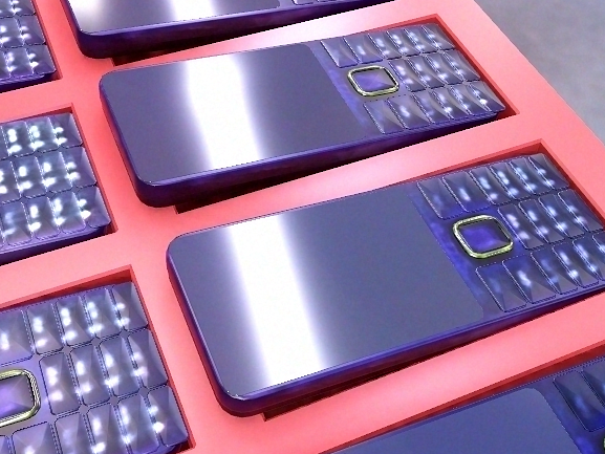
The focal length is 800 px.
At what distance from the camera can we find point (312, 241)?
222mm

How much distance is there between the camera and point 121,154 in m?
0.245

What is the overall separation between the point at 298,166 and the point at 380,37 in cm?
7.1

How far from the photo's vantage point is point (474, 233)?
0.232 m

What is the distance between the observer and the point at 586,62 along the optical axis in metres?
1.417

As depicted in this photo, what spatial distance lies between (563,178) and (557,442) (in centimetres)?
9.3

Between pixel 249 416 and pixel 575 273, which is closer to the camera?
pixel 249 416

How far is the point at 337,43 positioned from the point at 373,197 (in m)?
0.073

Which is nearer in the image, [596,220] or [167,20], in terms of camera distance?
[596,220]

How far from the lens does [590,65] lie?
1.412 meters

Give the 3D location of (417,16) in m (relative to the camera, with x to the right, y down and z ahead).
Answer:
(0.043, -0.079, 0.300)

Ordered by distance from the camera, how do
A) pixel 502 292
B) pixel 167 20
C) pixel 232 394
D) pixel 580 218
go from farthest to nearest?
pixel 167 20 → pixel 580 218 → pixel 502 292 → pixel 232 394

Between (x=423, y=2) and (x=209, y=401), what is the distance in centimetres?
18.1

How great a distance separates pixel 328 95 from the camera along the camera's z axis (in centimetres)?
26.3

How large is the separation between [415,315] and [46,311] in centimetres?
9.8

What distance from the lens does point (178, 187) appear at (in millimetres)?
231

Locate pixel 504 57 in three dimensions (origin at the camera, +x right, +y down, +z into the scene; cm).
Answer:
(7.3, -6.1, 28.8)

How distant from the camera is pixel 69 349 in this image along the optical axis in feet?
0.675

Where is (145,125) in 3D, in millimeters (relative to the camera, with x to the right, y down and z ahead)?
(-48, -31, 242)

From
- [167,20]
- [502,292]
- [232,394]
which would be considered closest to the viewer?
[232,394]

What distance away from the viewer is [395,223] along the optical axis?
0.756 ft

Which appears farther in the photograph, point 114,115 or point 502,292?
point 114,115

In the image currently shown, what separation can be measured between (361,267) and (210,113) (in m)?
0.072
